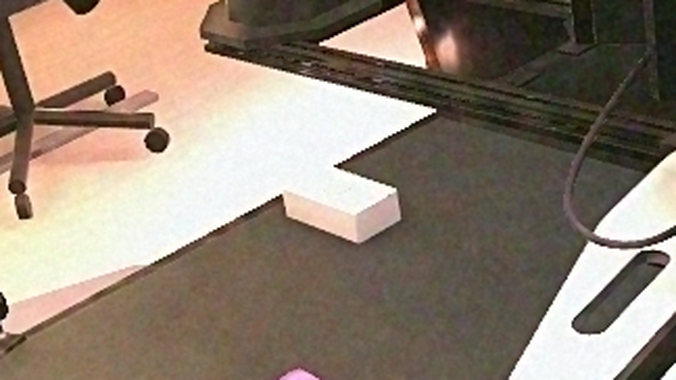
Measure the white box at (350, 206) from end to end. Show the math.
Physical size ≈ 7.5 cm
Edges: (286, 184), (396, 222)
Apparent size = √((396 - 286)² + (222 - 184)²) = 116 px
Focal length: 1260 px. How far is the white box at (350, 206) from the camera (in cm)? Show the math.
Depth = focal length · physical size / apparent size = 1260 · 7.5 / 116 = 81.5 cm
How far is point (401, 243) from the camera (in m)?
0.738
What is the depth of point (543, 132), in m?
0.818
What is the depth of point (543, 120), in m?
0.821
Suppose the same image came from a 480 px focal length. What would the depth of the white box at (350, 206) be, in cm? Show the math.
Depth = focal length · physical size / apparent size = 480 · 7.5 / 116 = 31.0 cm
